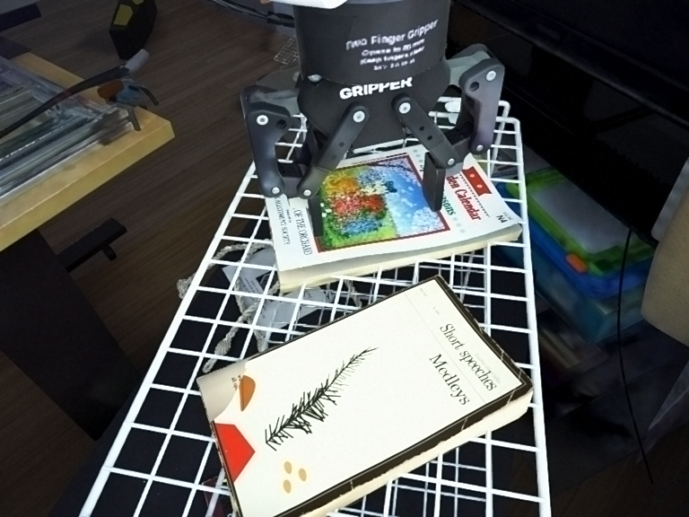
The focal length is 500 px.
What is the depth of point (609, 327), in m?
0.91
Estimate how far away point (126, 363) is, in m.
1.05
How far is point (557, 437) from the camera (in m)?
1.12
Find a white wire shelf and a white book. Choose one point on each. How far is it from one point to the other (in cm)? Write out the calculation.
White wire shelf: at (221, 231), depth ≈ 41.9 cm
White book: at (332, 414), depth ≈ 29.3 cm
Offset across the image ≈ 14.8 cm
Depth offset = 41.9 - 29.3 = 12.6 cm
Straight-line distance = √(offset across the image² + depth offset²) = √(14.8² + 12.6²) = 19.4 cm
